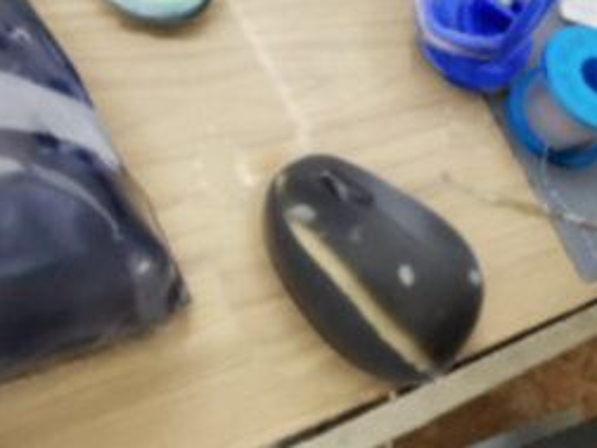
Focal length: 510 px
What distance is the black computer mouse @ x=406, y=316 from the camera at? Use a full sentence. The black computer mouse @ x=406, y=316 lies at roughly 6.3 inches from the camera.
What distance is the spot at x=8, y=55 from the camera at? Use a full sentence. The spot at x=8, y=55 lies at roughly 7.2 inches from the camera.
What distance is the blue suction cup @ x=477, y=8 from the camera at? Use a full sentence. The blue suction cup @ x=477, y=8 lies at roughly 9.3 inches from the camera.
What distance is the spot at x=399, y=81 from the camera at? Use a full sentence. The spot at x=399, y=81 lies at roughly 9.8 inches from the camera.
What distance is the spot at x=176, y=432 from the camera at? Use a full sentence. The spot at x=176, y=432 lies at roughly 6.5 inches from the camera.
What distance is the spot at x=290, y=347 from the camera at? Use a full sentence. The spot at x=290, y=347 lies at roughly 7.2 inches from the camera.
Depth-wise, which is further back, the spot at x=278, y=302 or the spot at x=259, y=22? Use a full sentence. From the camera's viewpoint, the farther of the spot at x=278, y=302 and the spot at x=259, y=22 is the spot at x=259, y=22.
